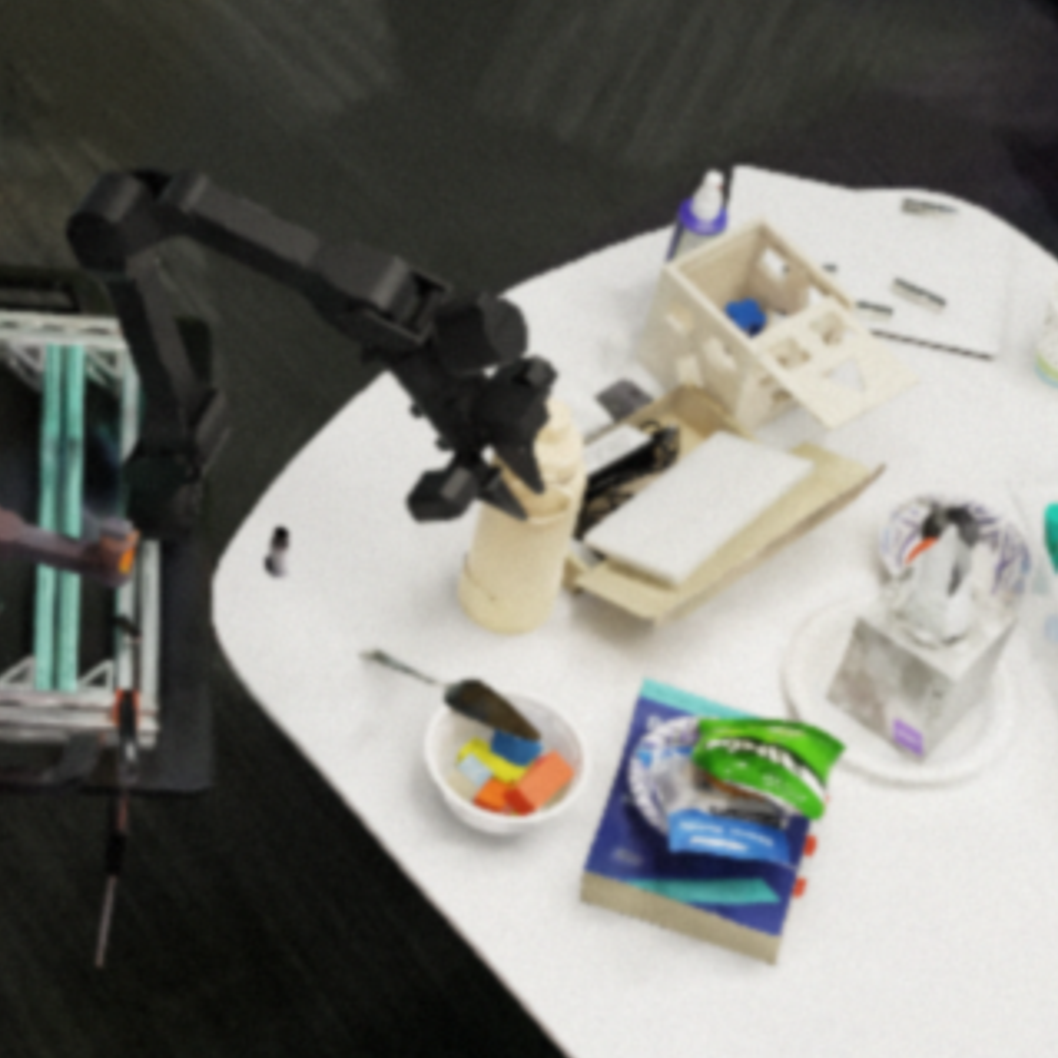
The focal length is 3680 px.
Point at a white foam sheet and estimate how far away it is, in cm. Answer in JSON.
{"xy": [708, 492], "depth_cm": 358.2}
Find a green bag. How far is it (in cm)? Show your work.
Location: (810, 754)
Opposite edges: (700, 727), (829, 779)
Size in the image = sqrt((829 - 700)^2 + (779 - 727)^2) = 139 px
Real size ≈ 13.0 cm
Distance = focal length * real size / size in the image = 3680 * 13.0 / 139 = 344.2 cm
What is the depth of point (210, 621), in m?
3.483
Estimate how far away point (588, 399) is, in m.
3.715
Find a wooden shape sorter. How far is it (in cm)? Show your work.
Location: (761, 379)
Opposite edges: (715, 401), (835, 280)
Size in the image = sqrt((835 - 715)^2 + (401 - 280)^2) = 170 px
Real size ≈ 17.0 cm
Distance = focal length * real size / size in the image = 3680 * 17.0 / 170 = 368.0 cm
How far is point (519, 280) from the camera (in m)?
4.914
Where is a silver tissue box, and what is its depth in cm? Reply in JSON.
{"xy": [890, 684], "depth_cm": 344.6}
